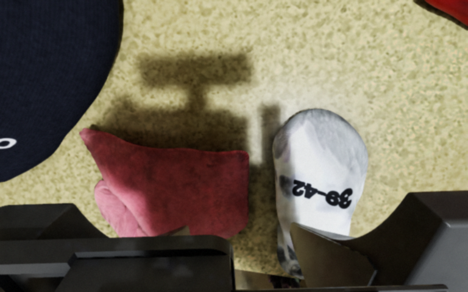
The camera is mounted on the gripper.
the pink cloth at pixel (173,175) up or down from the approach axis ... up
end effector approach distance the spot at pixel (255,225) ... 1.8 inches
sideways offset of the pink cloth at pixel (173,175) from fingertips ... 2.2 inches to the left
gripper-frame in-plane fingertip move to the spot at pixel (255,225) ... 0.7 inches to the right and 1.9 inches down
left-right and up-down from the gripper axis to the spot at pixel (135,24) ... 3.7 inches to the left and 5.2 inches up
